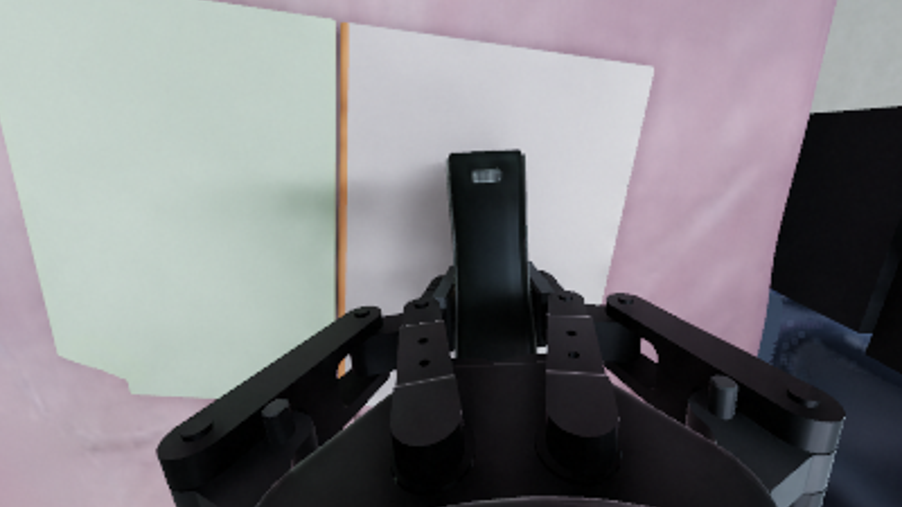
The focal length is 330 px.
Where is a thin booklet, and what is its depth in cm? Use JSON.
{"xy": [147, 131], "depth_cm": 15.9}
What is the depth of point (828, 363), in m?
0.344
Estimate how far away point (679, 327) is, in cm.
9.3
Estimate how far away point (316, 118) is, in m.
0.163
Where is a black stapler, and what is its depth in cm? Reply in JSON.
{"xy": [476, 197], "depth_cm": 12.1}
